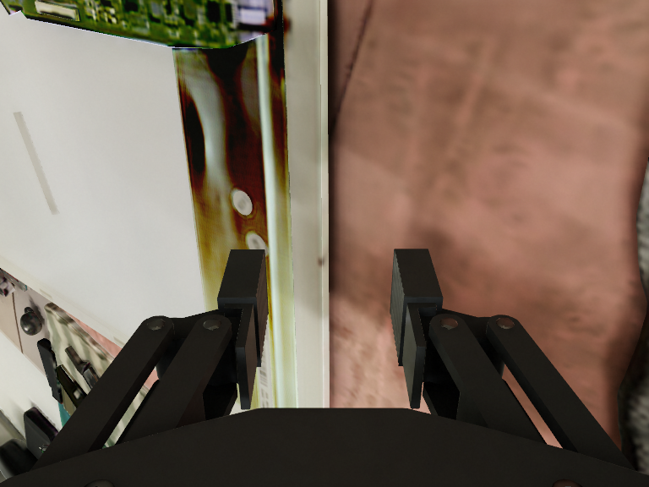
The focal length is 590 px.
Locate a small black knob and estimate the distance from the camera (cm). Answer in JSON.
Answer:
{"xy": [28, 324], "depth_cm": 37.4}

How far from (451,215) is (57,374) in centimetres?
28.1

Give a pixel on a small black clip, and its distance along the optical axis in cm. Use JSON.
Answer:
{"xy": [66, 383], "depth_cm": 34.2}

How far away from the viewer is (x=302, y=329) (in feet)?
0.629

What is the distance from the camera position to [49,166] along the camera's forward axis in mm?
261

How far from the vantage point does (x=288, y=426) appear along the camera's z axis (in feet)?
0.278

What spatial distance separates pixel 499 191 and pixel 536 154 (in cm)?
1.3

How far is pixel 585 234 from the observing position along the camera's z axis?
0.130 m

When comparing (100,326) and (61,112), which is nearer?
(61,112)

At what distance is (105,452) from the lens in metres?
0.081

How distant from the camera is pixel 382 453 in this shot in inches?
3.17

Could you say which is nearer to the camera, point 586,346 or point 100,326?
point 586,346

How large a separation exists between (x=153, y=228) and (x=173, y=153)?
0.040m

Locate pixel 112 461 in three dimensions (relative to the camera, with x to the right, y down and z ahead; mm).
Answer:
(-29, 29, 79)

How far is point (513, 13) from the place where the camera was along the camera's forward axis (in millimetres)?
122

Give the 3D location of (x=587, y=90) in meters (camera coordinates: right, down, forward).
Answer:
(0.053, -0.031, 0.118)

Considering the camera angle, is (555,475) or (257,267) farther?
(257,267)

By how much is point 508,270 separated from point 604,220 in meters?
0.027

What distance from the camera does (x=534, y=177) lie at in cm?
13.3
